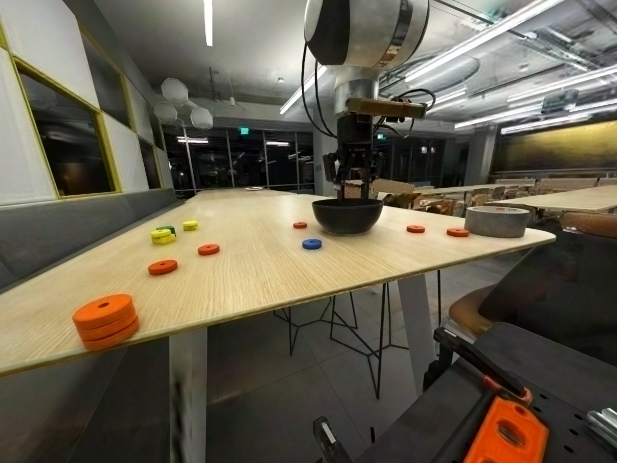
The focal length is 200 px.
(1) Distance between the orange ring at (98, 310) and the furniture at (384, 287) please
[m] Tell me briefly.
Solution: Estimated: 1.01 m.
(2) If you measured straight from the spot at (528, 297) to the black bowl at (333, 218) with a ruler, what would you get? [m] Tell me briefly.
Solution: Close to 0.56 m.
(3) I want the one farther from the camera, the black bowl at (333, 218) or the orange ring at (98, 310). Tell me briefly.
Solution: My answer is the black bowl.
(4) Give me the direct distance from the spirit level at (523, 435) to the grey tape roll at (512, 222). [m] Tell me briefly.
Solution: About 0.34 m, straight-line.
